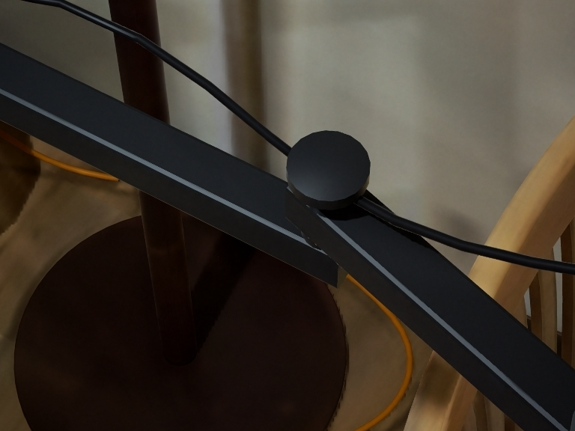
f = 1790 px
camera to the spot at pixel (537, 140) distance pls
Give it in feet. No need to be exact.
approx. 6 feet
What's the z-distance of the spot at pixel (382, 206) from the camera, in feet? No need to be exact.
approx. 2 feet
Say the depth of the spot at pixel (190, 138). Give it in feet. No need to be exact.
approx. 2 feet
How far is the spot at pixel (121, 298) away from the spot at pixel (537, 140), in feet? No need to be exact.
approx. 2 feet
Kindly provide the distance between the spot at pixel (0, 239) and the spot at pixel (195, 100). Give it in feet. No need to be exact.
approx. 1 foot
At what distance from the camera does the spot at pixel (121, 298) appear, in feet? No need to be exact.
approx. 7 feet
What's the depth to the spot at pixel (0, 239), in feet? No need to be exact.
approx. 7 feet
